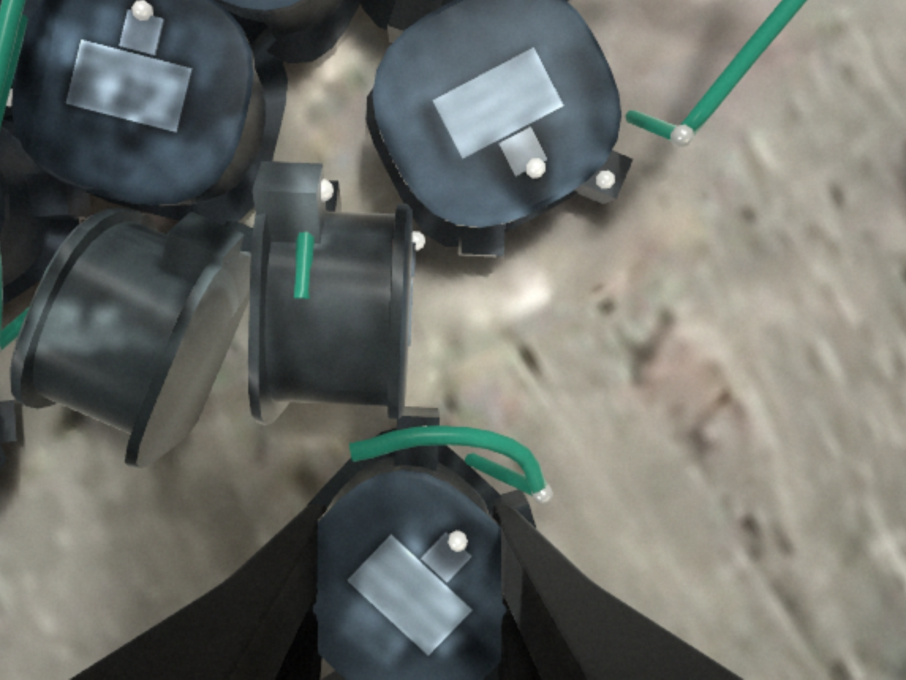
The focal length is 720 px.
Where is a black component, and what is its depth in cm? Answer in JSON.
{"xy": [381, 571], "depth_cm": 10.6}
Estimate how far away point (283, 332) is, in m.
0.10
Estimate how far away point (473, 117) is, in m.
0.10
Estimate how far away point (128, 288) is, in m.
0.10
